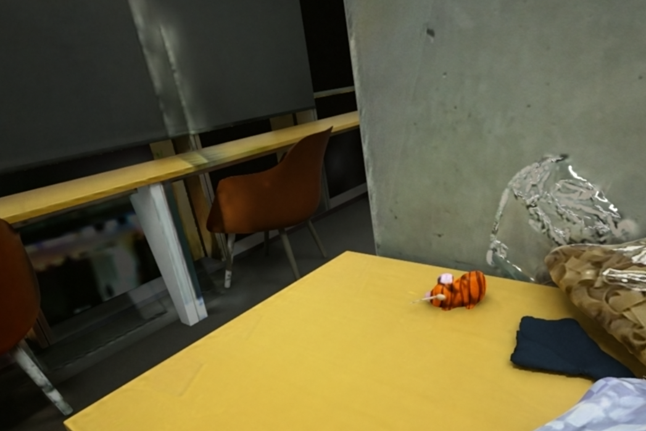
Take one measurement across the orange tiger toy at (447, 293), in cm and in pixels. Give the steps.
Real span ~ 4.6 cm
Edges: (446, 273), (449, 310)
Span in the image = sqrt((449 - 446)**2 + (310 - 273)**2) = 37 px
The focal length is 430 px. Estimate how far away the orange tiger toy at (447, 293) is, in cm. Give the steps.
Distance = focal length * real span / span in the image = 430 * 4.6 / 37 = 53.5 cm
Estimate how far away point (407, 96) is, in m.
0.58
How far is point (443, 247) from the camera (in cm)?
63.8
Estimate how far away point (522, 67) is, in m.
0.48
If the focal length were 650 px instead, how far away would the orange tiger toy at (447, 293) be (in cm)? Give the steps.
Distance = focal length * real span / span in the image = 650 * 4.6 / 37 = 80.8 cm
